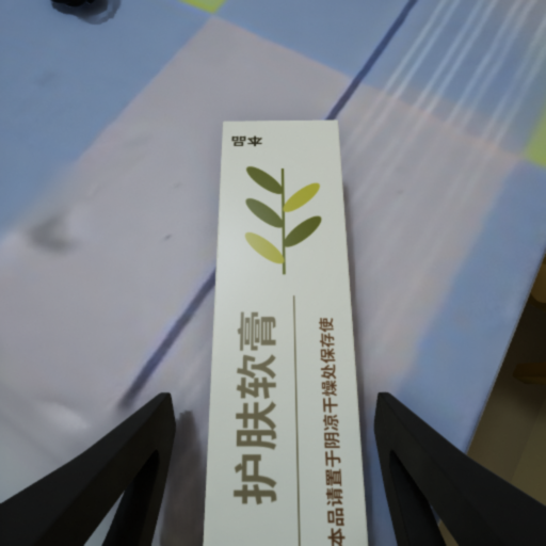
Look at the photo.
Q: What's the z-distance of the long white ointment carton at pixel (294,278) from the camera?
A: The distance between the lens and the long white ointment carton at pixel (294,278) is 100 millimetres.
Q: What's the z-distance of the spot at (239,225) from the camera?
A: The distance between the lens and the spot at (239,225) is 106 millimetres.
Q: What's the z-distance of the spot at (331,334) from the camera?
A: The distance between the lens and the spot at (331,334) is 96 millimetres.
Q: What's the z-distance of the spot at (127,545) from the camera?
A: The distance between the lens and the spot at (127,545) is 81 millimetres.
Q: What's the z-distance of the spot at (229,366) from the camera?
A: The distance between the lens and the spot at (229,366) is 94 millimetres.
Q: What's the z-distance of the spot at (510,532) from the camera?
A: The distance between the lens and the spot at (510,532) is 50 millimetres.
